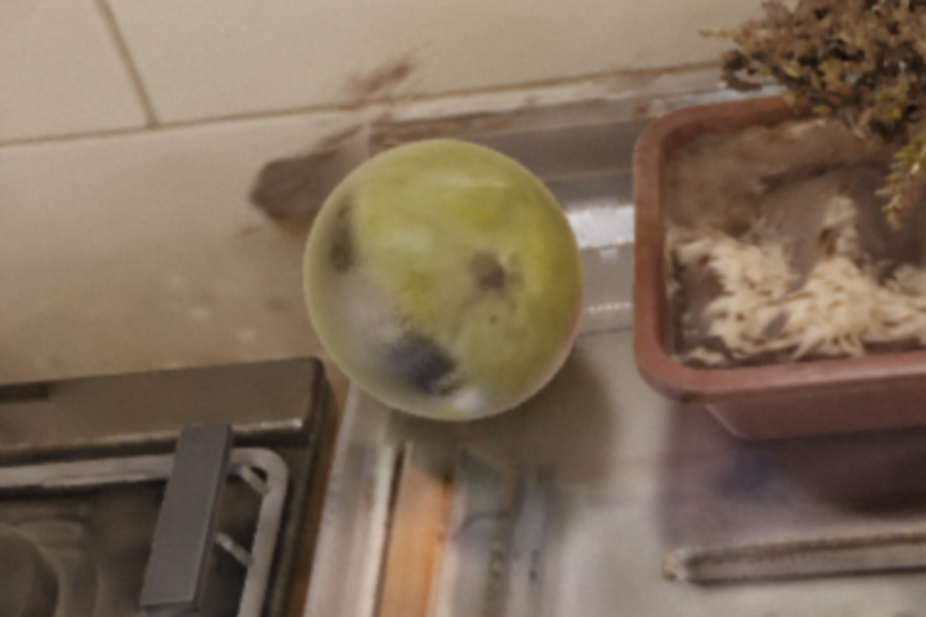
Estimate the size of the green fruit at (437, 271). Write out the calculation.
True size ≈ 11.0 cm
Opposite edges: (344, 178), (547, 381)
Size in pixels = √((547 - 344)² + (381 - 178)²) = 287 px
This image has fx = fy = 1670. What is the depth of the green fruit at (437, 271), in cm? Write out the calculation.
Distance from the camera = focal length × true size / size in pixels = 1670 × 11.0 / 287 = 64.0 cm
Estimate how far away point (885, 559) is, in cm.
57.3
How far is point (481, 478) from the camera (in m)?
0.630
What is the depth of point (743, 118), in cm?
69.7
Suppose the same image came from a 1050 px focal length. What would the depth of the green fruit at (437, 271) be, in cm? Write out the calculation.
Distance from the camera = focal length × true size / size in pixels = 1050 × 11.0 / 287 = 40.2 cm
